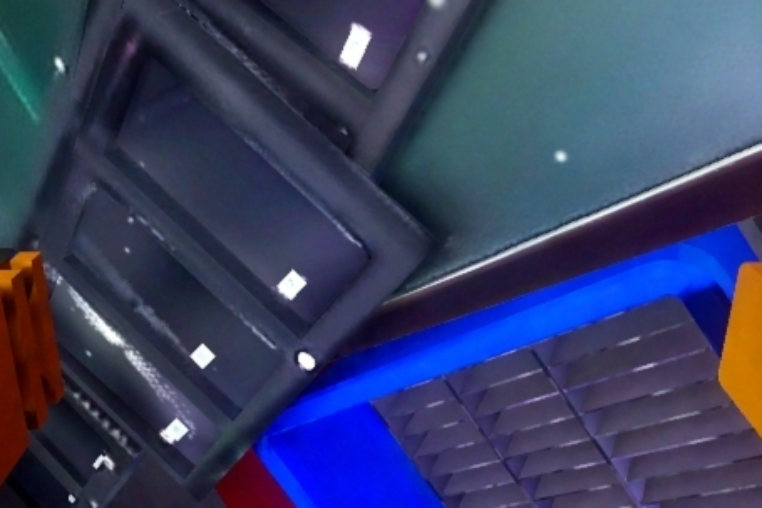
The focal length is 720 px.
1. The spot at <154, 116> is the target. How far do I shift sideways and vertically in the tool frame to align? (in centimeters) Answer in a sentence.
The in-plane displacement from the gripper axis to the spot at <154, 116> amounts to 13.0 centimeters to the left and 5.7 centimeters down.
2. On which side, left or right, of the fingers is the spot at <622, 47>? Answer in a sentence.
Measured against the claw, the spot at <622, 47> lies right.
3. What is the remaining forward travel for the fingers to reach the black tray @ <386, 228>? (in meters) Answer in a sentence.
The remaining forward travel before the fingers are even with the black tray @ <386, 228> is 0.267 meters.
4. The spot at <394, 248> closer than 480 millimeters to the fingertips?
Yep.
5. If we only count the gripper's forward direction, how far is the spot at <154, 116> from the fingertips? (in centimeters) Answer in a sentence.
Only counting the approach direction, the spot at <154, 116> is forward of the fingertip plane by 34.1 centimeters.
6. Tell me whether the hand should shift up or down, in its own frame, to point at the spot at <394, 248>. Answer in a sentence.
To aim directly at the spot at <394, 248>, the end effector must shift, in its own frame, down.
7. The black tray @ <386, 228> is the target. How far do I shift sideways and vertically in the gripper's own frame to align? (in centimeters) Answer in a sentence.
The sideways and vertical offset from the gripper's axis to the black tray @ <386, 228> is 0.2 centimeters to the right and 9.8 centimeters down.
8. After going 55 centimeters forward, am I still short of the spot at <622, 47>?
Nope.
